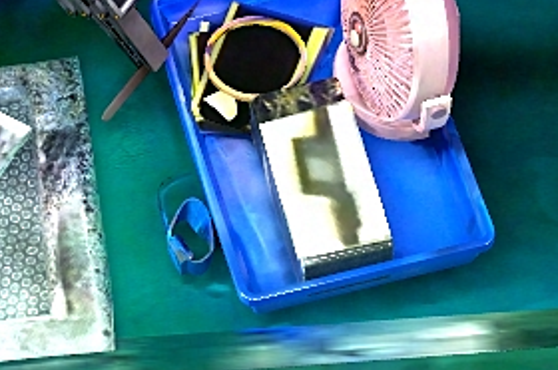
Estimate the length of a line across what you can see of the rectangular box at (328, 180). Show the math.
Real span ≈ 7.6 cm
Edge pixels: (279, 195), (370, 168)
Span in pixels = sqrt((370 - 279)^2 + (195 - 168)^2) = 95 px
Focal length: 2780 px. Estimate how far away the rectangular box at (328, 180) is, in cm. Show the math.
Depth = focal length * real span / span in pixels = 2780 * 7.6 / 95 = 222.4 cm
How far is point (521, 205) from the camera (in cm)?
226.7
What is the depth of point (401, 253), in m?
2.232
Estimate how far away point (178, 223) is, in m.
2.281
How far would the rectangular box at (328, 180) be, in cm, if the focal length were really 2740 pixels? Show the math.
Depth = focal length * real span / span in pixels = 2740 * 7.6 / 95 = 219.2 cm
